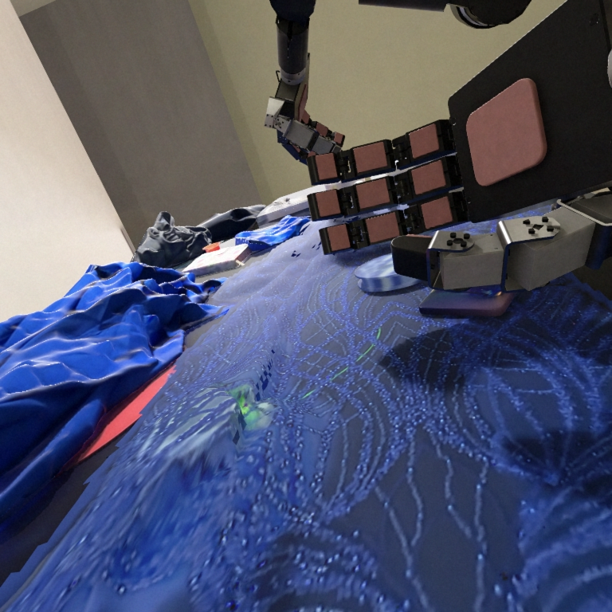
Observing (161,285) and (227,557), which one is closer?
(227,557)

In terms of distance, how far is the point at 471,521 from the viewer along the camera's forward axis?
0.21m

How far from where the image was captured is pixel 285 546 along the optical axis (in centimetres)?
23.1

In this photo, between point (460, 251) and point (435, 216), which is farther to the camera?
point (435, 216)

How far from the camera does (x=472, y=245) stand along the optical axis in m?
0.25

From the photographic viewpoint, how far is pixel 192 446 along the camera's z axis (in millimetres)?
270

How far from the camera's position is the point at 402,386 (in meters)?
0.33

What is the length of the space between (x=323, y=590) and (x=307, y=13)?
694 mm

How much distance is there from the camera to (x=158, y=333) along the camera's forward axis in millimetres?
606

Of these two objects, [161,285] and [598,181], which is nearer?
[598,181]

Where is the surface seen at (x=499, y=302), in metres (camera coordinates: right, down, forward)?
(0.179, -0.003, 0.380)

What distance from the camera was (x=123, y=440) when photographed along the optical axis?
1.275 feet

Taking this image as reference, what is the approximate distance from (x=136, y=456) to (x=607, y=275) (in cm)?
43.0

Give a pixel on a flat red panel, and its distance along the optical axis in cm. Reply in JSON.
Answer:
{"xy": [103, 433], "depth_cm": 41.9}

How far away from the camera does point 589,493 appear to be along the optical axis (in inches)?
7.96

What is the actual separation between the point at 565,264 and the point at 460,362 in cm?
11.0

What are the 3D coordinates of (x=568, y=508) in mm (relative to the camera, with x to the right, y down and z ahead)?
(127, 98, 199)

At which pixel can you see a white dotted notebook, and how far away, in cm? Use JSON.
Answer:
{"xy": [225, 258], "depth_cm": 94.2}

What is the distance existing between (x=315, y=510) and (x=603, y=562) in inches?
5.55
